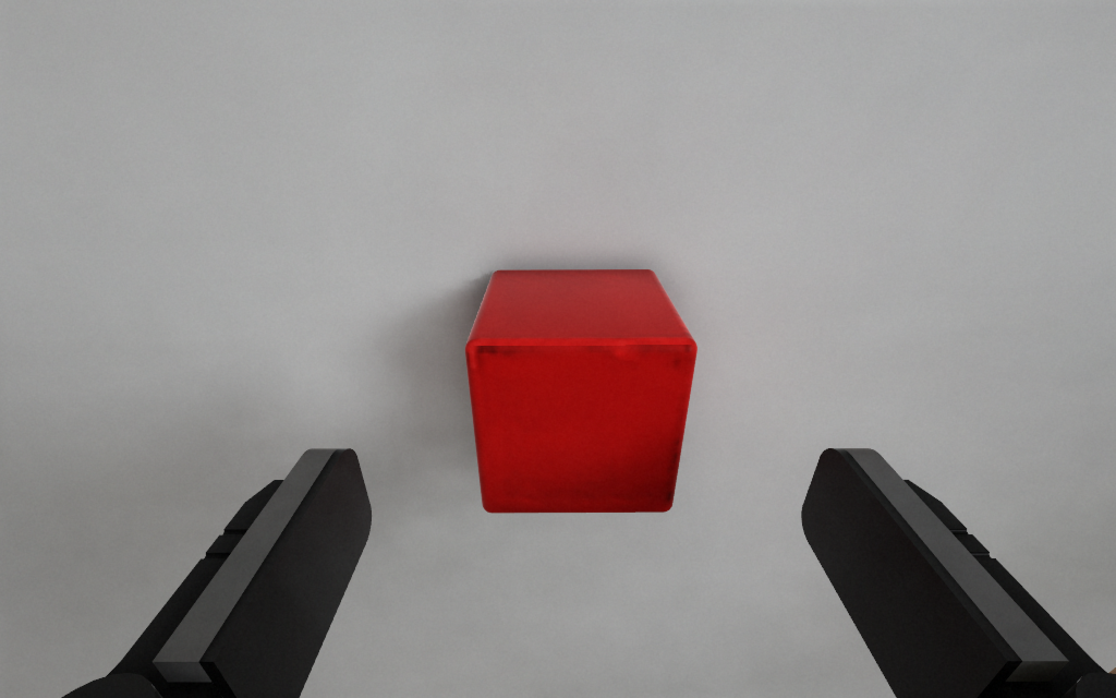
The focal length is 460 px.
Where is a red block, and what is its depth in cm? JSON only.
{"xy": [581, 407], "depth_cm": 9.6}
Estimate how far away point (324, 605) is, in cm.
7.2
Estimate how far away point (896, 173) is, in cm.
11.9
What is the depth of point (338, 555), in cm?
7.7
